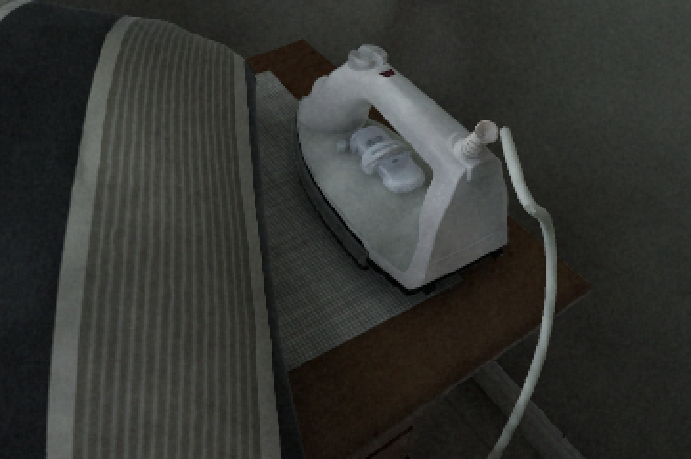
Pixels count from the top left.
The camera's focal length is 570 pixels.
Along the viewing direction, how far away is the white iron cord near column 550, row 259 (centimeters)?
Around 33 centimeters.
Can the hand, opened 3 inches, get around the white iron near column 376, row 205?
nope
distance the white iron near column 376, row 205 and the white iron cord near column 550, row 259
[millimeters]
156 millimeters or so.
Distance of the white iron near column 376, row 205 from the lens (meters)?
Estimated at 0.46 meters.
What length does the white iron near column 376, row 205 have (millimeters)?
It's 226 millimeters long.
